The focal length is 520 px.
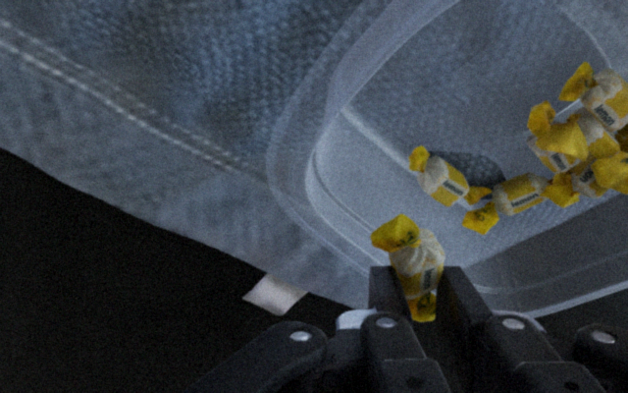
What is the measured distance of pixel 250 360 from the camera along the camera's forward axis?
0.104m

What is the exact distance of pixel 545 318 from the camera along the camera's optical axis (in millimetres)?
368

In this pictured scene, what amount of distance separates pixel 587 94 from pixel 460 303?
0.377 feet

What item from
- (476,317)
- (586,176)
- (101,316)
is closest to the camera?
(476,317)

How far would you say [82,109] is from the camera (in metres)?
0.223

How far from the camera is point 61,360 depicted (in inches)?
16.55

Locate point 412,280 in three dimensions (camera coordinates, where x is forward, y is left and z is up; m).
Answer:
(0.154, -0.029, -0.025)

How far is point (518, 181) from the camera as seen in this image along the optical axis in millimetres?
244

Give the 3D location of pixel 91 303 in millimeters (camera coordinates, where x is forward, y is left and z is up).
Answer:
(355, 153, -73)

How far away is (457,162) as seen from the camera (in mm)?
242

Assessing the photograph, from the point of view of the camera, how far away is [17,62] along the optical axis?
20.7cm

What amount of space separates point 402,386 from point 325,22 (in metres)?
0.142

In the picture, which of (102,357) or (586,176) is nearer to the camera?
(586,176)

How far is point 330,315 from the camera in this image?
0.366 metres

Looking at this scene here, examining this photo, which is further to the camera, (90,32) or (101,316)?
(101,316)

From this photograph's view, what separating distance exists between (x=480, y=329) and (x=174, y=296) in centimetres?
26.0

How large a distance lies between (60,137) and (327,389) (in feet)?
0.593

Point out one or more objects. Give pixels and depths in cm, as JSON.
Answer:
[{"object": "sweet", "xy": [601, 103], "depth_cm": 20.0}]
